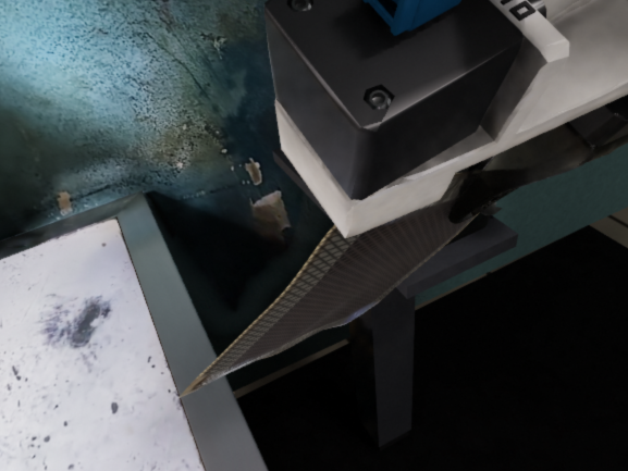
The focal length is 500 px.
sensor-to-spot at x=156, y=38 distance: 17 inches
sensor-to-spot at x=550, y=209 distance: 35 inches
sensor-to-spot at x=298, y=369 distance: 31 inches
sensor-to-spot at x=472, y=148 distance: 4 inches
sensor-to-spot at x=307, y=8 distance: 3 inches
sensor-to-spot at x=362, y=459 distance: 26 inches
